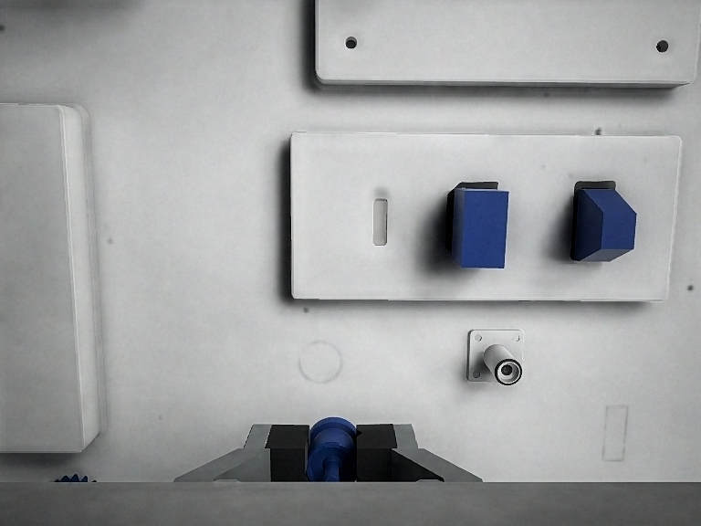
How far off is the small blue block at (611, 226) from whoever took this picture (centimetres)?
approximately 16.5 centimetres
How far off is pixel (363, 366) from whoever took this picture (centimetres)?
approximately 19.9 centimetres
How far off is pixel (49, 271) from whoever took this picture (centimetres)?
approximately 17.9 centimetres
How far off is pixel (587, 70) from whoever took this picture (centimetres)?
approximately 17.6 centimetres
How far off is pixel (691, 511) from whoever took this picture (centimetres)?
approximately 9.7 centimetres
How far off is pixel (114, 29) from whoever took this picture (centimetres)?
approximately 18.1 centimetres
